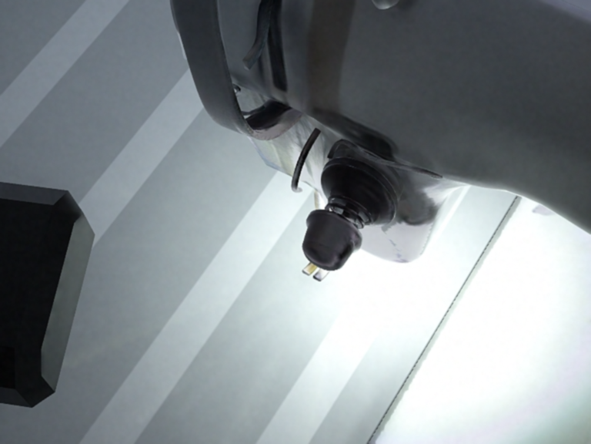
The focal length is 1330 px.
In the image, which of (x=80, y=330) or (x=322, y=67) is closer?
(x=322, y=67)

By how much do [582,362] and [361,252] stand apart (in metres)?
0.092

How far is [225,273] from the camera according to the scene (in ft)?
1.655

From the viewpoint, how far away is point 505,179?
1.136ft

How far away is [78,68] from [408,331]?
7.40 inches

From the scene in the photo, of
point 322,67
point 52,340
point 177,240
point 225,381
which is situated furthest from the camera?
point 177,240

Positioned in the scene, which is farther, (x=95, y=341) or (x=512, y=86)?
(x=95, y=341)

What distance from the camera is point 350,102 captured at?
0.355 meters

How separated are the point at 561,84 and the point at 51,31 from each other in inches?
12.77

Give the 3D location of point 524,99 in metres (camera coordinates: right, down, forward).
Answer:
(0.054, -0.029, 0.314)

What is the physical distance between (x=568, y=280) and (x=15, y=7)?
270mm

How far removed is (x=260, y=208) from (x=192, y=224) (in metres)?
0.027

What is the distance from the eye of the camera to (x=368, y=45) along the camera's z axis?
33.1 centimetres

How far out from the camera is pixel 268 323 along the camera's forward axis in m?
0.491

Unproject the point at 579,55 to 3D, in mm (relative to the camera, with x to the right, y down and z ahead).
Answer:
(64, -37, 299)

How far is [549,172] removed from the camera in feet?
1.087

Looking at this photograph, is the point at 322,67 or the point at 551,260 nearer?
the point at 322,67

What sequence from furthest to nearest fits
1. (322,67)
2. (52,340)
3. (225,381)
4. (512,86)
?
(225,381) > (52,340) > (322,67) > (512,86)

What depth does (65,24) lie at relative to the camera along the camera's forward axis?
580 millimetres

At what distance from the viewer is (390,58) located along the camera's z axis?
1.079 ft

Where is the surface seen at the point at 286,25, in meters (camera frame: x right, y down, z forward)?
(-0.002, -0.051, 0.346)

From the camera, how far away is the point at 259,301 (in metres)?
0.497

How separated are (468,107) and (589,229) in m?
0.048
